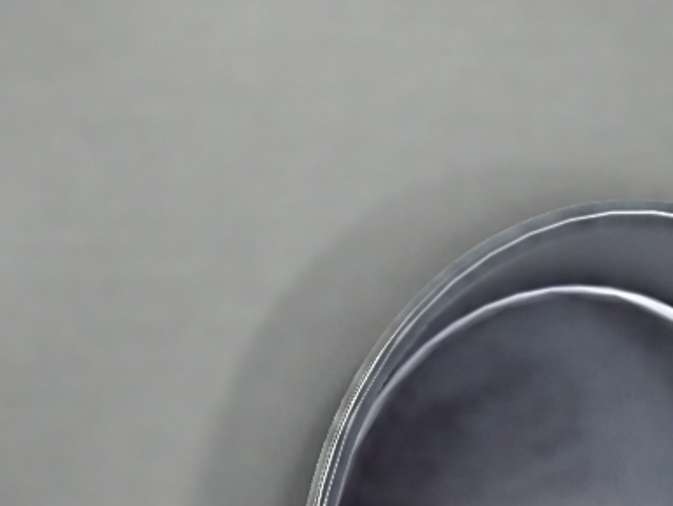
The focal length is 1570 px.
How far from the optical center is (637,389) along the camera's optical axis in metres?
0.26

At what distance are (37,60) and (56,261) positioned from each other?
0.101ft

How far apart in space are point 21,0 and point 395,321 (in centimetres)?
7.5

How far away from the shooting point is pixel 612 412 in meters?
0.26

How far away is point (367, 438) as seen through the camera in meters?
0.25

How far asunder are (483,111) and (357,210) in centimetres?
3.0

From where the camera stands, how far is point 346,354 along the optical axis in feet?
0.81

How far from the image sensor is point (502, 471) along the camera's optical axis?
252 millimetres

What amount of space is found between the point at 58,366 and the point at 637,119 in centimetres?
11.0

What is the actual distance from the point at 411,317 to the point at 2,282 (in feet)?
0.20

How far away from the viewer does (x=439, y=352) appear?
0.25 meters

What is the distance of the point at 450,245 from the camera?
0.26 meters

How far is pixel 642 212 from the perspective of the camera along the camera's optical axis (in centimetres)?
24.3

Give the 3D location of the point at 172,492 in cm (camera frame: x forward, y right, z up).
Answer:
(23.4, -2.4, -3.6)

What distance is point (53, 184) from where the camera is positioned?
0.24m

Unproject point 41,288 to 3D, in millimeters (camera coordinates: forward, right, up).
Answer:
(233, -43, -5)

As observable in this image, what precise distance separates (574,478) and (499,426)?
0.052ft

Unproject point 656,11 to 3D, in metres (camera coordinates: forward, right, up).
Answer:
(0.280, 0.057, 0.043)
